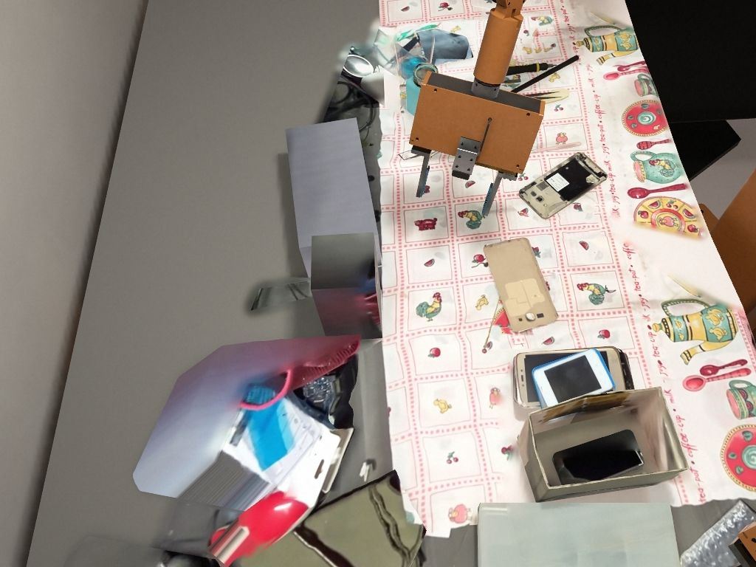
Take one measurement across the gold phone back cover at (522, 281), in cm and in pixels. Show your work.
Actual span ≈ 7.7 cm
Edge pixels: (497, 290), (542, 274)
Apparent span = √((542 - 497)² + (290 - 274)²) = 48 px
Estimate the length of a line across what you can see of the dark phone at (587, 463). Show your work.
Actual span ≈ 11.7 cm
Edge pixels: (557, 473), (638, 447)
Apparent span = √((638 - 557)² + (473 - 447)²) = 85 px
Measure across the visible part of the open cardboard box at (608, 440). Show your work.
Actual span ≈ 19.6 cm
Edge pixels: (520, 454), (676, 431)
Apparent span = √((676 - 520)² + (454 - 431)²) = 158 px
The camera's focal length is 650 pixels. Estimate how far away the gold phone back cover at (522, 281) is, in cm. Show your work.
Distance = focal length × actual span / apparent span = 650 × 7.7 / 48 = 104.3 cm
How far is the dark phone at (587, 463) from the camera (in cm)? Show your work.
Distance = focal length × actual span / apparent span = 650 × 11.7 / 85 = 89.5 cm
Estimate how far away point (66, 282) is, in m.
1.301
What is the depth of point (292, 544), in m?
0.852
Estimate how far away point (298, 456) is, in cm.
89.3
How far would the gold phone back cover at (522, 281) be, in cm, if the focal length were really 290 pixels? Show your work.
Distance = focal length × actual span / apparent span = 290 × 7.7 / 48 = 46.5 cm
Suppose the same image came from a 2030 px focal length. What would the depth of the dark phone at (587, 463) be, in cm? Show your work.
Distance = focal length × actual span / apparent span = 2030 × 11.7 / 85 = 279.4 cm
